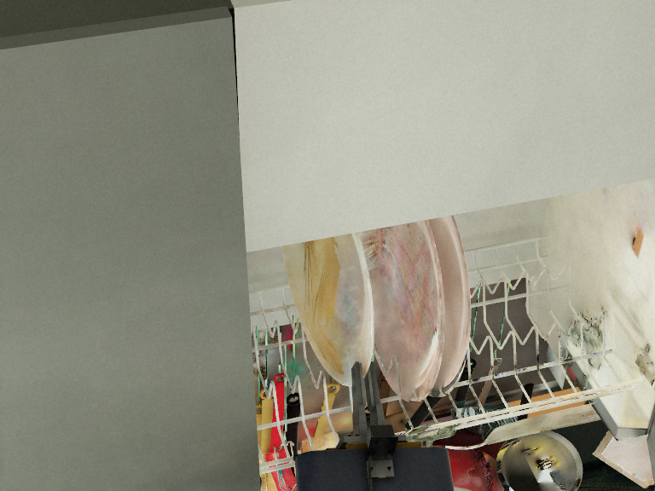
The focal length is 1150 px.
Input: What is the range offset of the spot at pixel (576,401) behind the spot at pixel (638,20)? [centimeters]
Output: Around 39.4cm, I think.
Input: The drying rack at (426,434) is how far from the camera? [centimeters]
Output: I'd estimate 133.9cm.
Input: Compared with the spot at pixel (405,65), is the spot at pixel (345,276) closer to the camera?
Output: Nope
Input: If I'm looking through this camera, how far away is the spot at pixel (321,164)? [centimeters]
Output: Approximately 98.9cm.
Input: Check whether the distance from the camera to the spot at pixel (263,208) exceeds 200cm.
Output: Nope
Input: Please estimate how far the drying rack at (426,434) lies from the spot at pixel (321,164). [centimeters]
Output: Close to 47.0cm.
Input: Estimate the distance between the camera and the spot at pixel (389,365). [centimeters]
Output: Depth: 141.8cm.
